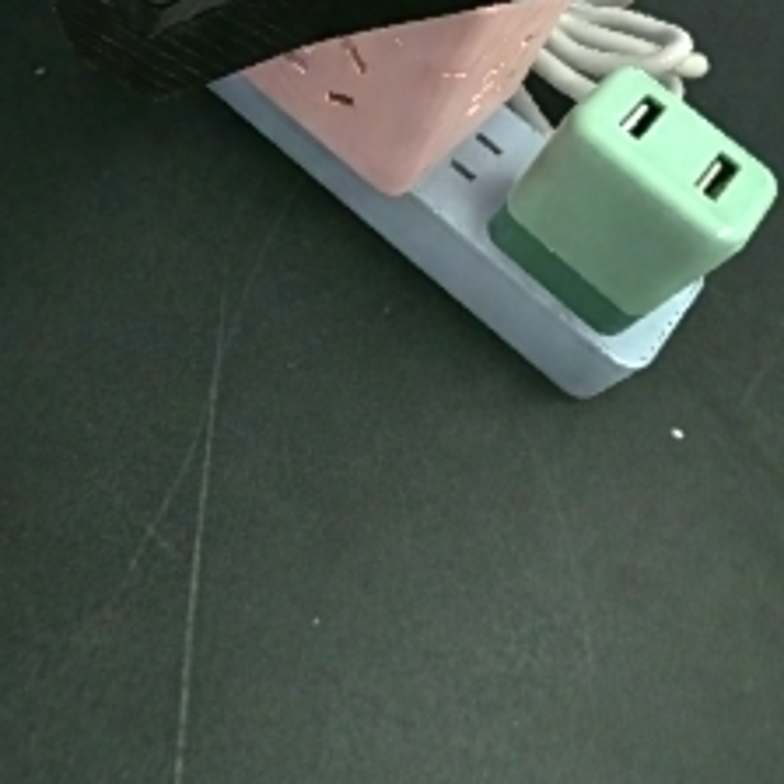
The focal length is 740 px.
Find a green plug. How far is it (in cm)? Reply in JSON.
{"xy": [670, 173], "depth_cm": 13.9}
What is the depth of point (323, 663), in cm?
15.6
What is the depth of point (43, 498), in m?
0.159
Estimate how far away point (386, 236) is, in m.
0.203
